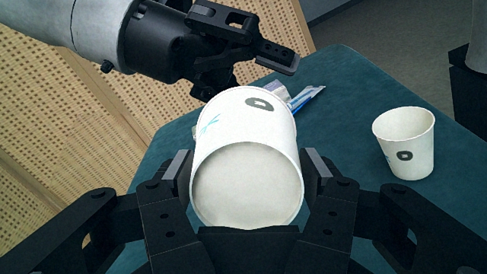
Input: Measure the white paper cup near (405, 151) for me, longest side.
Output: I'd say 10 cm.
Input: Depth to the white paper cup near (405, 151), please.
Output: Looks like 36 cm.
